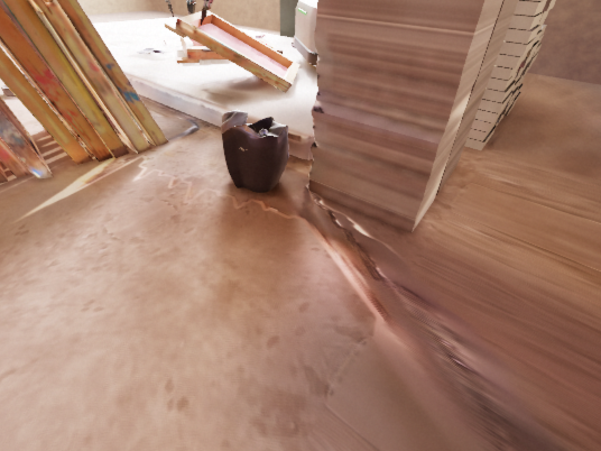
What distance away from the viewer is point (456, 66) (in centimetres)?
45.0

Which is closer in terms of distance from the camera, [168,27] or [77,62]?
[77,62]

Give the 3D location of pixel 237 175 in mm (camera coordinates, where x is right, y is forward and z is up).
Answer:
(-148, 743, 123)

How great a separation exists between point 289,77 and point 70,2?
2.257 ft

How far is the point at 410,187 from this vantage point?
23.97 inches

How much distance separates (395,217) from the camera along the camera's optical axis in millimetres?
667

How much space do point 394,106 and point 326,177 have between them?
0.219 m

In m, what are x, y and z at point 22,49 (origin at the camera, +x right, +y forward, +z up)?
(-0.573, 0.646, 0.368)

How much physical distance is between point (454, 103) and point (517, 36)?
1.668 feet

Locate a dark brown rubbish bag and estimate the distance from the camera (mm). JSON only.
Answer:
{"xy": [247, 148], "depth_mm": 670}

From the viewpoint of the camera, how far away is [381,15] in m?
0.472

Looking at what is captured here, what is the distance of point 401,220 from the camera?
661mm

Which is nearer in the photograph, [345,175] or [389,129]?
[389,129]

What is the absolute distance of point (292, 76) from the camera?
1.184m

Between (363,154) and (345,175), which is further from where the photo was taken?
(345,175)

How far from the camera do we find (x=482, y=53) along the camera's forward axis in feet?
1.736

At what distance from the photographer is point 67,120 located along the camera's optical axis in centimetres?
75.7

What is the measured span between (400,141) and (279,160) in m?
0.275
